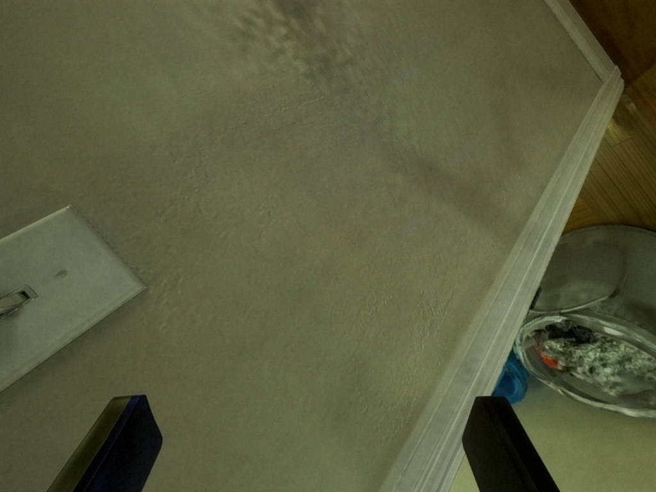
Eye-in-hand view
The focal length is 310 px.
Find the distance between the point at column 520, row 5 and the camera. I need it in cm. ~73.3 cm
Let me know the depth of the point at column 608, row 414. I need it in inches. ~42.8 in
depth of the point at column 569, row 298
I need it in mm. ~955 mm
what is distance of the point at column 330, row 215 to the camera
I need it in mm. ~327 mm
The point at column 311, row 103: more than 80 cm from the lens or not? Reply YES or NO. NO
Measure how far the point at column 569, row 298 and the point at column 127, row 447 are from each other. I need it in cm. ~119.5 cm
